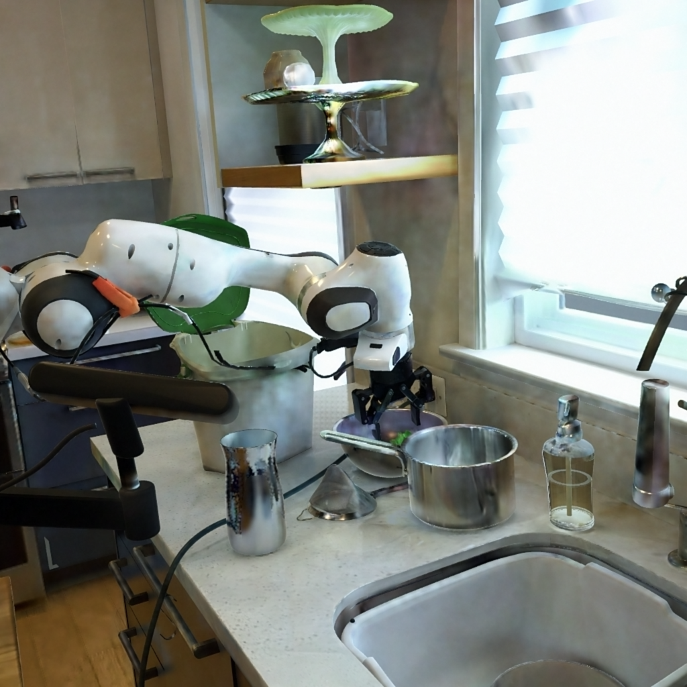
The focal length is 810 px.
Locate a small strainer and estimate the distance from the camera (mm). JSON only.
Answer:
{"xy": [329, 494], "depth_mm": 1227}

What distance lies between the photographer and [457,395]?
5.130 ft

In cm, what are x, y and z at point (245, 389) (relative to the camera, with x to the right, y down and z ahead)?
(-16.7, 7.9, 137.8)

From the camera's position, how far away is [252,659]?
2.934ft

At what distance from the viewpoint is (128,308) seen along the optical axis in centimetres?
106.5

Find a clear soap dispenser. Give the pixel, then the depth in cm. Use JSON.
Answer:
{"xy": [577, 472], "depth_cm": 110.9}

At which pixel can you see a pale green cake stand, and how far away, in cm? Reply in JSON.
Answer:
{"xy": [321, 23], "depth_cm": 137.2}

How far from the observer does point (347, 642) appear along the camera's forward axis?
3.145 feet

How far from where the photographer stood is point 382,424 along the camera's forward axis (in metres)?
1.48

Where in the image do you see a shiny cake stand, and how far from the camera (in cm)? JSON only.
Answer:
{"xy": [322, 95], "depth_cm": 137.6}

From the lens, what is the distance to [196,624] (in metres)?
1.16

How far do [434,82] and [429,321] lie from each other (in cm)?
46.0

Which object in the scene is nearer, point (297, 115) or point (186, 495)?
point (186, 495)

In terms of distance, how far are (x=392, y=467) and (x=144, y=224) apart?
553mm

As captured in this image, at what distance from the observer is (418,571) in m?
1.07

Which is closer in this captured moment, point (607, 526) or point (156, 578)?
point (607, 526)

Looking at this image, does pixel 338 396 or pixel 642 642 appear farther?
pixel 338 396

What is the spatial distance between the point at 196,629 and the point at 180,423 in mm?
628

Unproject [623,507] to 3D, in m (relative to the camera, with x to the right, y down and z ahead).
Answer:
(0.418, 0.245, 1.203)

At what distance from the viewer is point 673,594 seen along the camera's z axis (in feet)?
3.27

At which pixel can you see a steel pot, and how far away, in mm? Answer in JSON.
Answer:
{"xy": [468, 486], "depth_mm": 1135}

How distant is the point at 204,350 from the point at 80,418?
1.44 m
